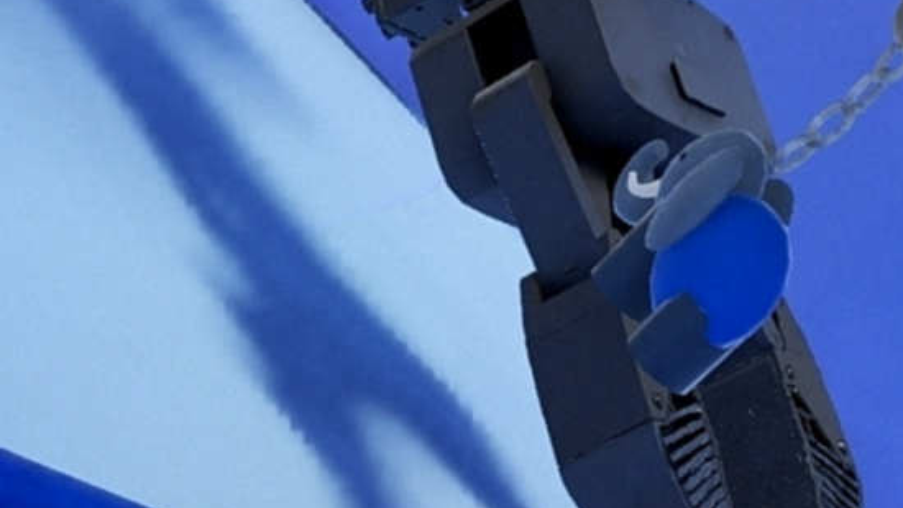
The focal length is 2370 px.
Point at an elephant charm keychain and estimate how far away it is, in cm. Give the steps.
Location: (673, 280)
Edge pixels: (620, 310), (768, 177)
Apparent span = √((768 - 620)² + (310 - 177)²) = 199 px
Actual span ≈ 2.5 cm
Distance = focal length · actual span / apparent span = 2370 · 2.5 / 199 = 29.8 cm
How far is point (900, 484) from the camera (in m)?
0.784
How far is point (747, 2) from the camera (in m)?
0.789
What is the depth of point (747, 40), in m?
0.791
